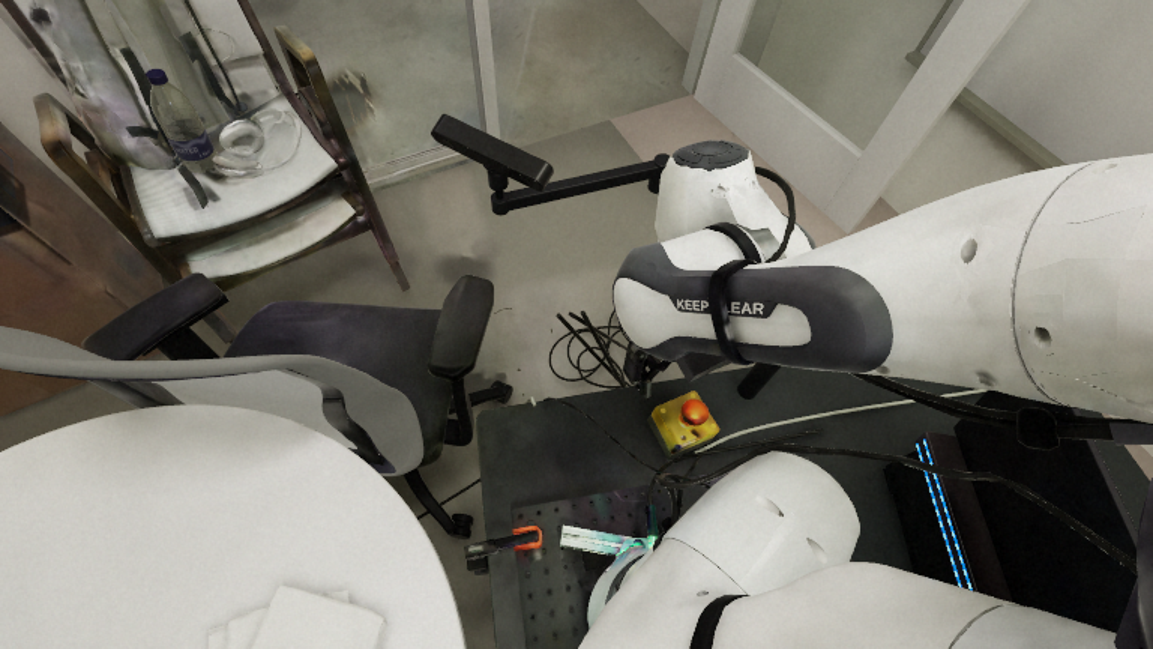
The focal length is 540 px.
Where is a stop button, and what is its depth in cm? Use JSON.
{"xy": [676, 433], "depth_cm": 79.1}
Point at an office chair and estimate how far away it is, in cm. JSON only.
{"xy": [404, 383], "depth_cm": 115.9}
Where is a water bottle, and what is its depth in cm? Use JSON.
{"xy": [197, 158], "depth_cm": 127.4}
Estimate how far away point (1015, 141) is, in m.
1.65
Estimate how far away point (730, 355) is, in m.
0.35
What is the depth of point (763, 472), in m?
0.41
